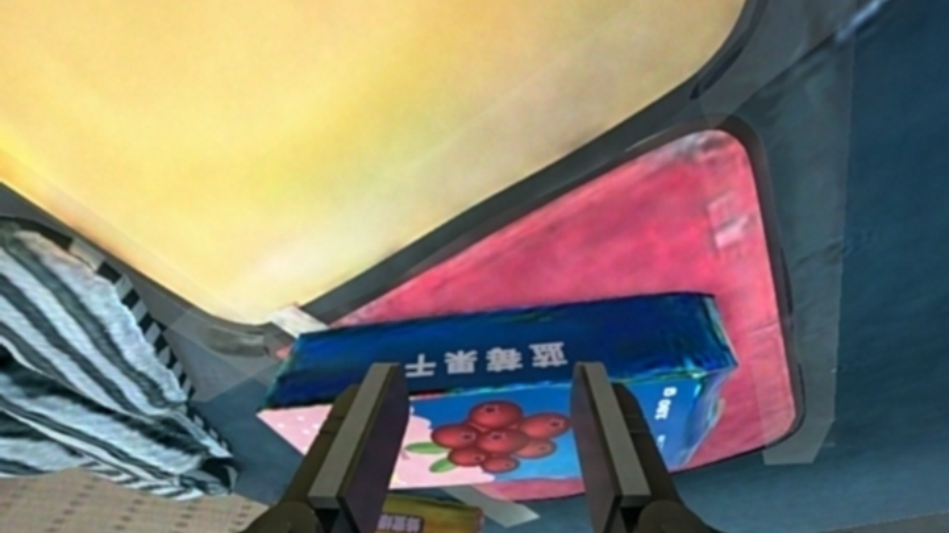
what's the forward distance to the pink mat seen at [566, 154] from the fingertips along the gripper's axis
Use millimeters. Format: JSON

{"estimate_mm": 81}

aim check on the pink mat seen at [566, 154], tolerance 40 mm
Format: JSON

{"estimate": false}

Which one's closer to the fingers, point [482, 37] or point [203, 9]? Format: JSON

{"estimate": "point [482, 37]"}

